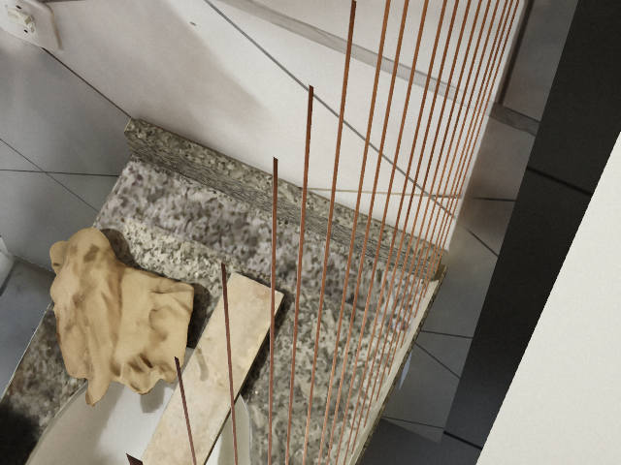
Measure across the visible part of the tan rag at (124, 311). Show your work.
True size ~ 19.5 cm
Edge pixels: (107, 238), (144, 394)
Size in the image = sqrt((144 - 107)**2 + (394 - 238)**2) = 160 px
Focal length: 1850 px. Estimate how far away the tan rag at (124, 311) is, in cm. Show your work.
Depth = focal length * true size / size in the image = 1850 * 19.5 / 160 = 225.5 cm
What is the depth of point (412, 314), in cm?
226.0
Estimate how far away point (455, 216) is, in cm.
210.8
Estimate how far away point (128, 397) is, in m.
2.326
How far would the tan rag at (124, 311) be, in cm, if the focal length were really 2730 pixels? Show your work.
Depth = focal length * true size / size in the image = 2730 * 19.5 / 160 = 332.7 cm
